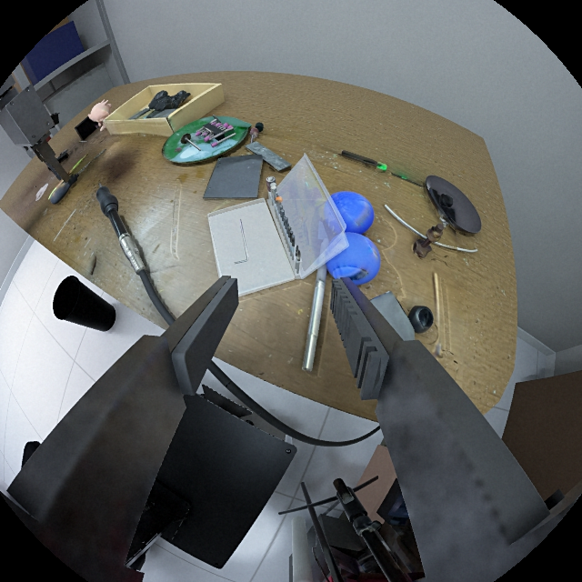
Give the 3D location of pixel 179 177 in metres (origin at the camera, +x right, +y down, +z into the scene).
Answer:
(-0.143, -0.145, 0.268)

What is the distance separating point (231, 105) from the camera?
0.343 metres

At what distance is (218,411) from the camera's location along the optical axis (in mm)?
539

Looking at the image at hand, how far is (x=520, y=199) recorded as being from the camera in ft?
1.454

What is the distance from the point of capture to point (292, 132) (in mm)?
303

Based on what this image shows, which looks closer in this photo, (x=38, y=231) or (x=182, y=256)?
(x=182, y=256)

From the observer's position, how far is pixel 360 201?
8.07 inches

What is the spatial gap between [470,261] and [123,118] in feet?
2.183

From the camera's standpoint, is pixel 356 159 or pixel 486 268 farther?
pixel 356 159

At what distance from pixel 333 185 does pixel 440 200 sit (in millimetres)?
138

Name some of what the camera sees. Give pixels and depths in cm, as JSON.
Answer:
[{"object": "black cable", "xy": [292, 433], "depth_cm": 19.5}, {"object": "black tapered container", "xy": [83, 302], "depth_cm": 70.9}, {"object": "bit case", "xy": [305, 203], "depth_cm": 20.6}, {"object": "dark grey square sheet", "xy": [233, 170], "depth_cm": 25.9}, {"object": "black dish", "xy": [466, 214], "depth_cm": 25.0}]

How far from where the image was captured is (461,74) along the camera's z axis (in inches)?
11.26

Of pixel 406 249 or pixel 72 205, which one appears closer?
pixel 406 249

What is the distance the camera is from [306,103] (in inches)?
13.55

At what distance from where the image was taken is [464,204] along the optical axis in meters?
0.253

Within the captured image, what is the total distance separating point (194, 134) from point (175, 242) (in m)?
0.209

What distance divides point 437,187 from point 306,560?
36.21 inches

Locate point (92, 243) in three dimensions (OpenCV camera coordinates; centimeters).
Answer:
(-25.1, -6.0, 23.3)
